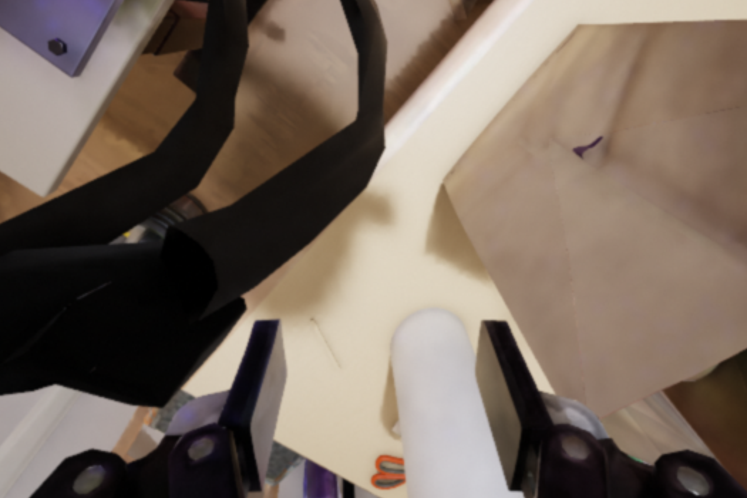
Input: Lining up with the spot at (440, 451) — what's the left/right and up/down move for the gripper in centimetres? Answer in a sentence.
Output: Slide 6.8 cm right and 28.9 cm down.
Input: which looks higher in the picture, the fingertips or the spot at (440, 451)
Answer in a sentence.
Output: In the picture, the fingertips appear higher than the spot at (440, 451).
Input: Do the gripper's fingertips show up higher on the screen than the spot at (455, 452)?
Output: Yes.
